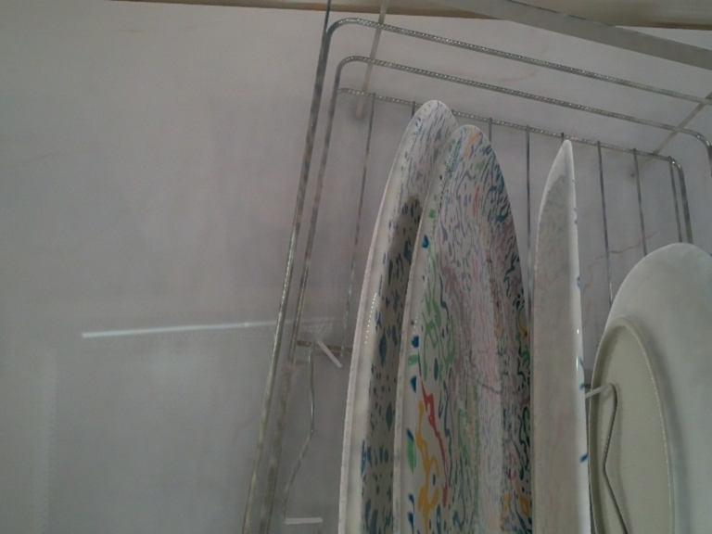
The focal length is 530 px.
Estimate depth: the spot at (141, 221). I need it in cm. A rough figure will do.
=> Its depth is about 36 cm.
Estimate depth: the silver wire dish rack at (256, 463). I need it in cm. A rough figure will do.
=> Its depth is about 21 cm.
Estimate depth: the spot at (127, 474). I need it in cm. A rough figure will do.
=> Its depth is about 30 cm.
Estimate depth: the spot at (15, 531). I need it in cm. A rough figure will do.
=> Its depth is about 28 cm.
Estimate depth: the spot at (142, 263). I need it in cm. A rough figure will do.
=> Its depth is about 35 cm.
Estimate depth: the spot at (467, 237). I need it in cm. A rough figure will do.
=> Its depth is about 22 cm.
